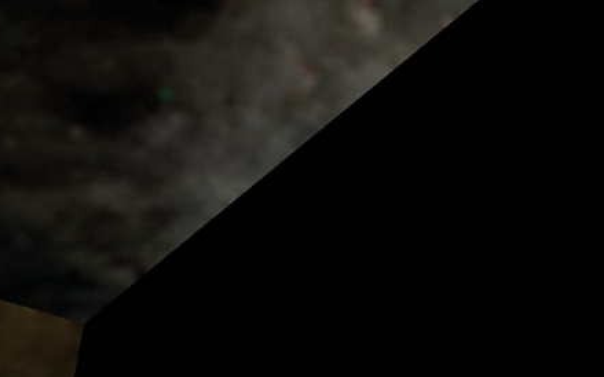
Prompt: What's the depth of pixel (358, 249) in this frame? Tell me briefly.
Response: Roughly 102.1cm from the viewpoint.

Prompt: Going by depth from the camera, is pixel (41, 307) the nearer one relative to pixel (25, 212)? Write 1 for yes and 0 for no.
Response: 0

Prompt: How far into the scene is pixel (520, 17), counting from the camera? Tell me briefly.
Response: Depth: 96.8cm.

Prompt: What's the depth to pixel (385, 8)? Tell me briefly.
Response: Approximately 106.5cm.

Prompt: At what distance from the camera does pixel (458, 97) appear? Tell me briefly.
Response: Roughly 99.7cm.

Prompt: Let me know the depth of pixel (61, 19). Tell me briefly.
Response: 103.1cm or so.

